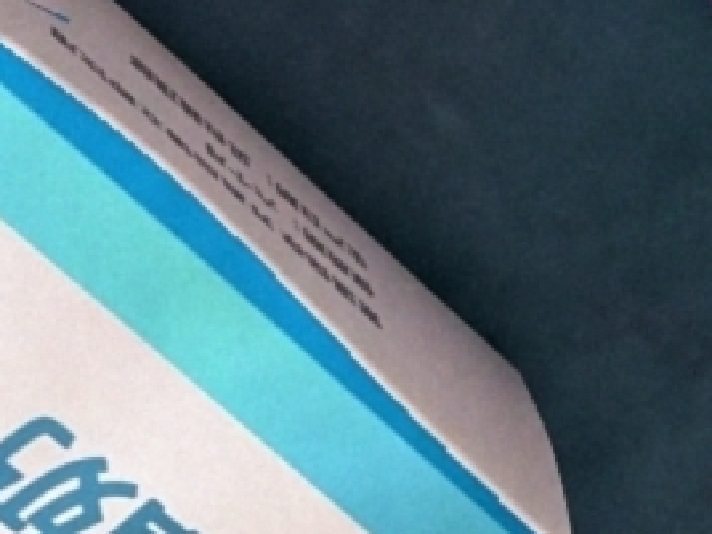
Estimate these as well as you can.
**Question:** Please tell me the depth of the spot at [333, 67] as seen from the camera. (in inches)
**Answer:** 9.2

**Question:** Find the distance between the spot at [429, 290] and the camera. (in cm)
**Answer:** 24.8

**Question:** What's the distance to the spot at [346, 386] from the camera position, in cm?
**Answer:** 20.7

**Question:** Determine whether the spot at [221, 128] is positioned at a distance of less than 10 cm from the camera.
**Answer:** Nope.

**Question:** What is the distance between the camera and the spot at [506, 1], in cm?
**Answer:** 23.2

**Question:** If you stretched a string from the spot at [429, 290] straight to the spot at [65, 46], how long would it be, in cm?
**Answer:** 6.9

